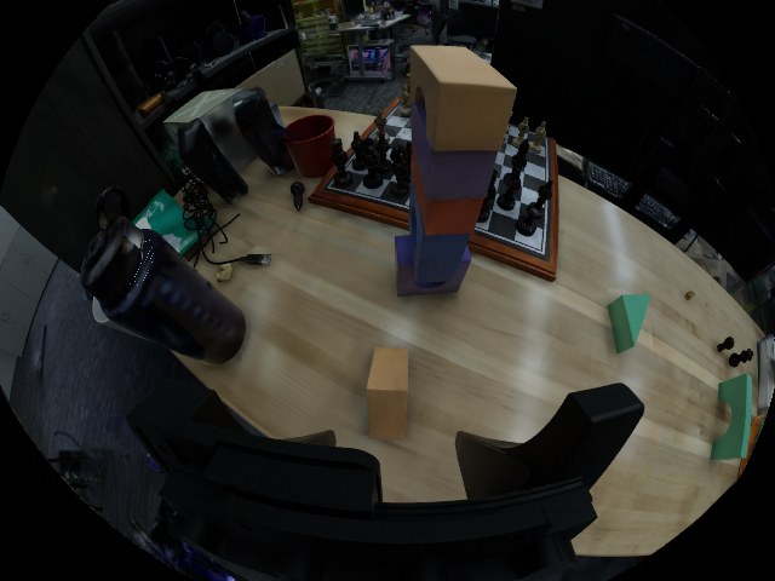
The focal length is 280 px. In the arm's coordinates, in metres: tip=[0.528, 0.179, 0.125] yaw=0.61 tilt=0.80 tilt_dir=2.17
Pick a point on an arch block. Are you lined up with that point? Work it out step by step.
Arch block: at (463, 79)
Spot straight below the gripper: (396, 428)
Error right in the picture ≈ 0.031 m
Error up in the picture ≈ 0.137 m
Picture right, in the arm's axes = (cos(yaw), sin(yaw)) = (cos(0.61), sin(0.61)) = (0.820, 0.573)
Picture up, in the arm's axes = (-sin(yaw), cos(yaw)) = (-0.573, 0.820)
Move = error right × picture right + error up × picture up = 0.031 × (0.820, 0.573) + 0.137 × (-0.573, 0.820) = (-0.053, 0.130) m
Target = tip + move = (0.528, 0.179) + (-0.053, 0.130) = (0.475, 0.309) m
Length of the move = √((-0.053)² + 0.130²) = 0.140 m
Lined up (within 0.02 m)? 0.140 ≥ 0.02, so no
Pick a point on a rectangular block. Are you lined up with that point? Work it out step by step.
Rectangular block: at (392, 415)
Spot straight below the gripper: (396, 428)
Error right in the picture ≈ -0.004 m
Error up in the picture ≈ 0.014 m
Picture right, in the arm's axes = (cos(yaw), sin(yaw)) = (cos(0.61), sin(0.61)) = (0.820, 0.573)
Picture up, in the arm's axes = (-sin(yaw), cos(yaw)) = (-0.573, 0.820)
Move = error right × picture right + error up × picture up = -0.004 × (0.820, 0.573) + 0.014 × (-0.573, 0.820) = (-0.011, 0.009) m
Target = tip + move = (0.528, 0.179) + (-0.011, 0.009) = (0.517, 0.188) m
Length of the move = √((-0.011)² + 0.009²) = 0.014 m
Lined up (within 0.02 m)? 0.014 < 0.02, so yes
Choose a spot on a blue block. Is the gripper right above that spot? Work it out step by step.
Blue block: at (448, 252)
Spot straight below the gripper: (396, 428)
Error right in the picture ≈ 0.041 m
Error up in the picture ≈ 0.135 m
Picture right, in the arm's axes = (cos(yaw), sin(yaw)) = (cos(0.61), sin(0.61)) = (0.820, 0.573)
Picture up, in the arm's axes = (-sin(yaw), cos(yaw)) = (-0.573, 0.820)
Move = error right × picture right + error up × picture up = 0.041 × (0.820, 0.573) + 0.135 × (-0.573, 0.820) = (-0.044, 0.134) m
Target = tip + move = (0.528, 0.179) + (-0.044, 0.134) = (0.484, 0.313) m
Length of the move = √((-0.044)² + 0.134²) = 0.141 m
Lined up (within 0.02 m)? 0.141 ≥ 0.02, so no
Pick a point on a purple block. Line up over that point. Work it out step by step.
Purple block: at (455, 182)
Spot straight below the gripper: (396, 428)
Error right in the picture ≈ 0.035 m
Error up in the picture ≈ 0.133 m
Picture right, in the arm's axes = (cos(yaw), sin(yaw)) = (cos(0.61), sin(0.61)) = (0.820, 0.573)
Picture up, in the arm's axes = (-sin(yaw), cos(yaw)) = (-0.573, 0.820)
Move = error right × picture right + error up × picture up = 0.035 × (0.820, 0.573) + 0.133 × (-0.573, 0.820) = (-0.048, 0.129) m
Target = tip + move = (0.528, 0.179) + (-0.048, 0.129) = (0.480, 0.308) m
Length of the move = √((-0.048)² + 0.129²) = 0.138 m
Lined up to begin with (within 0.02 m)? 0.138 ≥ 0.02, so no
